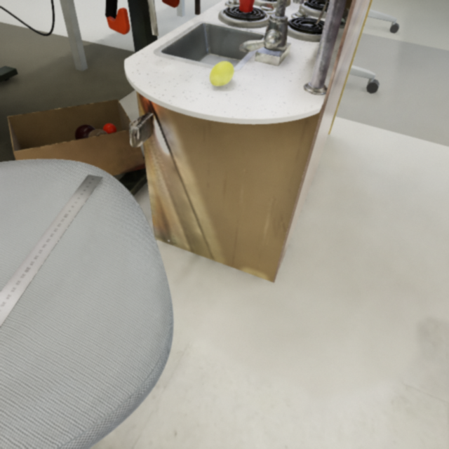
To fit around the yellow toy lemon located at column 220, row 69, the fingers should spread 0.047 m.
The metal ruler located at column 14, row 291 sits 0.412 m from the camera.
